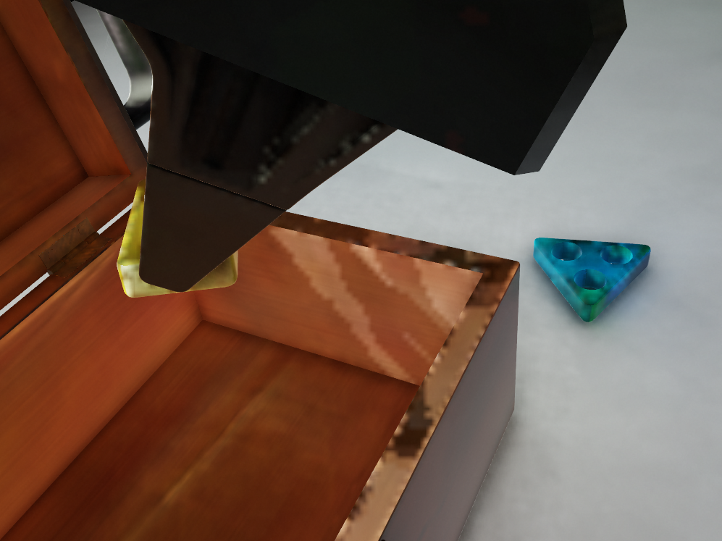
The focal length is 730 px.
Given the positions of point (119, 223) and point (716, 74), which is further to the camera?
point (716, 74)

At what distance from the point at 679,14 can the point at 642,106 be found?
14.4cm

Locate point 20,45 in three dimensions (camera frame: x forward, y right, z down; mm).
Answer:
(246, -115, -76)

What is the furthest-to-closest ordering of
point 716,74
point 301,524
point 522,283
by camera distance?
point 716,74 → point 522,283 → point 301,524

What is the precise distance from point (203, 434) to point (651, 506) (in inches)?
5.80

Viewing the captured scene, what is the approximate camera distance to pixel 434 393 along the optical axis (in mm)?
179

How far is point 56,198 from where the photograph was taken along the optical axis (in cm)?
26.3

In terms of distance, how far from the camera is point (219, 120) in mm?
134

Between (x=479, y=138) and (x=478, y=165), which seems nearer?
(x=479, y=138)

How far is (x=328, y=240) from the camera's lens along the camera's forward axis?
9.23 inches

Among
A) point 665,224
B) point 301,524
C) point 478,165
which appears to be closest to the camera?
point 301,524

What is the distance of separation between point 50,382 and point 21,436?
0.72 inches

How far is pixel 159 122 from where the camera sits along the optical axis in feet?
0.42

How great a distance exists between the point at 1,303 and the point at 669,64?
15.94 inches

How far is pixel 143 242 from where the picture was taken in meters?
0.15

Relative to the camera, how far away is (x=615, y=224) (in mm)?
334

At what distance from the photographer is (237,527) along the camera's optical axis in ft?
0.73

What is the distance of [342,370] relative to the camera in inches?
10.56

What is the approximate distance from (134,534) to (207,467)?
3.0 cm

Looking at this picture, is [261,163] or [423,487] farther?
[423,487]

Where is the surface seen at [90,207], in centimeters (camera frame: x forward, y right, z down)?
(24.7, -9.2, -2.1)

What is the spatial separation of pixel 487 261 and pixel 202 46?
157mm

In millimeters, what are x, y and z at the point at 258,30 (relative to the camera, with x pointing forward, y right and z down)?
(69, -10, -23)
